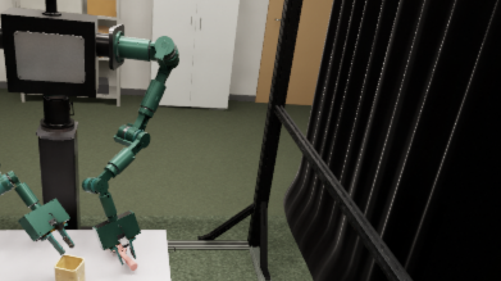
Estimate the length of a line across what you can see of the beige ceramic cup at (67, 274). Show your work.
Physical span: about 10.0 cm
Endpoints: (55, 274), (85, 274)
Span in pixels = 85 - 55 = 30 px
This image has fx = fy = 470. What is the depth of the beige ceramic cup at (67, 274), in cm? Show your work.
Distance = focal length * physical span / span in pixels = 470 * 10.0 / 30 = 156.7 cm
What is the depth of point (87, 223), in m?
3.13
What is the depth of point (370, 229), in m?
1.52
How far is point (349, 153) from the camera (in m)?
2.62
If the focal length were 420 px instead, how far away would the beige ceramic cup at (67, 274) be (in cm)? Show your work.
Distance = focal length * physical span / span in pixels = 420 * 10.0 / 30 = 140.0 cm
